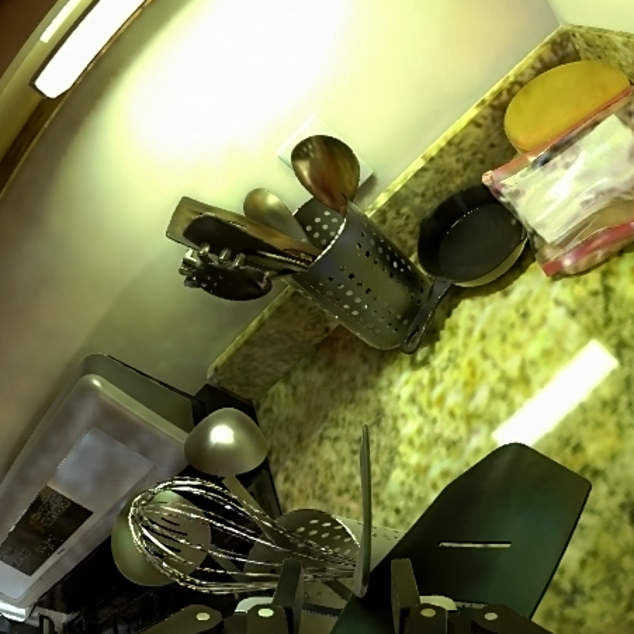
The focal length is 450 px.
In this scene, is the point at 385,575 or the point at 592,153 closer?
the point at 385,575

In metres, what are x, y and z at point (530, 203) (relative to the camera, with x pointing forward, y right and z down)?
(0.434, 0.230, -0.121)

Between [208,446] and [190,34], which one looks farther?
[190,34]

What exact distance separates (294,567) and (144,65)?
48.7 cm

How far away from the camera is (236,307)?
0.63m

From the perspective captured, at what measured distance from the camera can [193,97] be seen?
451 mm

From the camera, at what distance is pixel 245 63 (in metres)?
0.44

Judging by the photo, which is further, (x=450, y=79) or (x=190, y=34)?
(x=450, y=79)

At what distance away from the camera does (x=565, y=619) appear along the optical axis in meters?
0.28

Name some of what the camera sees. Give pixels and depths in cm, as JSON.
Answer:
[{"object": "shiny brown spoon", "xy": [321, 170], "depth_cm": 47.3}, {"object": "silver wire whisk", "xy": [137, 513], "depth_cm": 28.3}, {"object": "thin flat utensil", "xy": [366, 550], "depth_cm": 16.1}, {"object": "small black skillet", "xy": [466, 220], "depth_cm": 58.5}, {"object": "steel ladle", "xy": [214, 444], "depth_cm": 32.6}, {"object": "food bag", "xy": [589, 198], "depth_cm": 38.8}]

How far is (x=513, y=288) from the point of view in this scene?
19.01 inches

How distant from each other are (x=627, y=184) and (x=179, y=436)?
0.58 meters

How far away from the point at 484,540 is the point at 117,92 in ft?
1.72

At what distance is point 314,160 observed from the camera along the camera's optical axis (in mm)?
468

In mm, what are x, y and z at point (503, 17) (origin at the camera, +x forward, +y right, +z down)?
(473, 249, -404)

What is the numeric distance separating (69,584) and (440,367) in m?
0.85

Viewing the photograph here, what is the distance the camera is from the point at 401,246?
0.62m

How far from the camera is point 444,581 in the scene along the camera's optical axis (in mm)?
195
